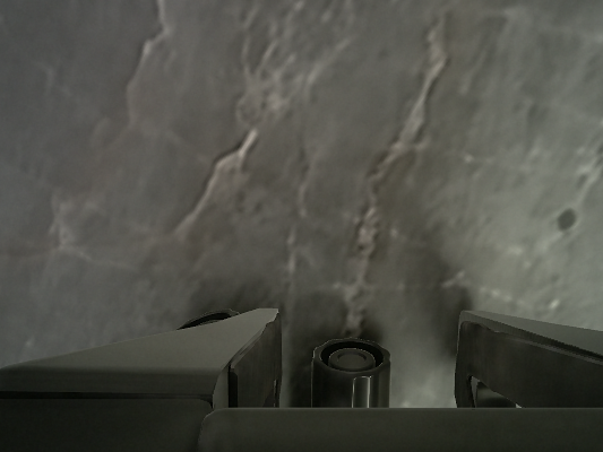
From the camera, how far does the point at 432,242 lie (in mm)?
143

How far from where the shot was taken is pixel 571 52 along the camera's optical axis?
13.0 cm

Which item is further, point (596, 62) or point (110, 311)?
point (110, 311)

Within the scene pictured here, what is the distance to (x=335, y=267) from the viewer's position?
0.15 metres

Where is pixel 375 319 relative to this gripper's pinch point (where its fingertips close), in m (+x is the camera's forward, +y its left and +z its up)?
(0.006, -0.001, 0.005)

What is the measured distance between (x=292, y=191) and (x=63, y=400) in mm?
83

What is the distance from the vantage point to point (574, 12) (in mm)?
128

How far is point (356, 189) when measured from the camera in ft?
0.47

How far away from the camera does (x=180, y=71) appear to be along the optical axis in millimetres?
140

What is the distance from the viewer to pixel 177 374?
6.8cm

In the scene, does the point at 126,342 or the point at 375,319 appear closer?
the point at 126,342

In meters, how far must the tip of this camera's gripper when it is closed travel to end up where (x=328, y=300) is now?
0.01

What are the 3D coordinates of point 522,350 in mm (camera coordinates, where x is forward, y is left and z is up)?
(104, -27, -15)

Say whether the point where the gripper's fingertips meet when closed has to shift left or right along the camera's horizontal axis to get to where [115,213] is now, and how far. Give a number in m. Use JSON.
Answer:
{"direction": "left", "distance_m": 0.044}

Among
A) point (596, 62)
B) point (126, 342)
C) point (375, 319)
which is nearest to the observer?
point (126, 342)

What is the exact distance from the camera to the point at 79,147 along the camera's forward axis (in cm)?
14.8

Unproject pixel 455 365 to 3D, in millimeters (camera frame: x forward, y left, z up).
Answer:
(150, -27, -24)

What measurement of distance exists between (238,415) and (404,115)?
0.08 meters

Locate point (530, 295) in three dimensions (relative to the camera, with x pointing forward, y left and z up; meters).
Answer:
(0.144, -0.038, -0.012)

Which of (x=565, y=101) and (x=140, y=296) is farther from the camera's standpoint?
(x=140, y=296)

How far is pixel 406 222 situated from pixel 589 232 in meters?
0.03

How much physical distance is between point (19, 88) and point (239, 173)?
40mm

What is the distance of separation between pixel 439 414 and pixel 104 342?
109mm

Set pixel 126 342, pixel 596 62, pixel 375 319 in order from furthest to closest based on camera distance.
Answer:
1. pixel 375 319
2. pixel 596 62
3. pixel 126 342

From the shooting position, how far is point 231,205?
147 mm
